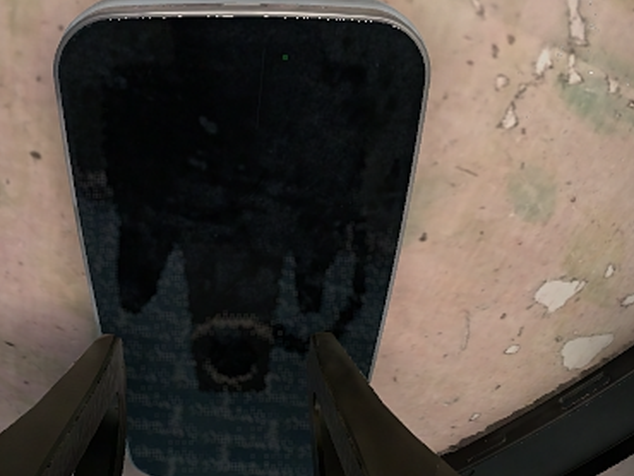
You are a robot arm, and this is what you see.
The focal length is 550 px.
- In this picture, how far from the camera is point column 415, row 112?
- 10.4cm
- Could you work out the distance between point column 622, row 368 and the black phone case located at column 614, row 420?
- 4.9cm
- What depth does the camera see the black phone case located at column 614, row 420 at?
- 20.5cm
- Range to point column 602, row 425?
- 20.6cm
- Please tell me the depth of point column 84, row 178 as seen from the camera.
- 10.4cm
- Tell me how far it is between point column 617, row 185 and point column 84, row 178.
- 13.6cm
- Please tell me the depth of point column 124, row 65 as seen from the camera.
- 9.3cm
